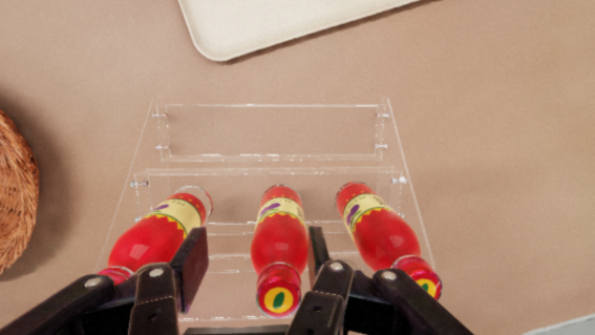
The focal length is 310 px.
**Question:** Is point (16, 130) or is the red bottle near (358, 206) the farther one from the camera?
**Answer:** point (16, 130)

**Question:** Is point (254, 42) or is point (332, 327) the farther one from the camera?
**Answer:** point (254, 42)

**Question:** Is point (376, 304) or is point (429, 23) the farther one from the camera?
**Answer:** point (429, 23)

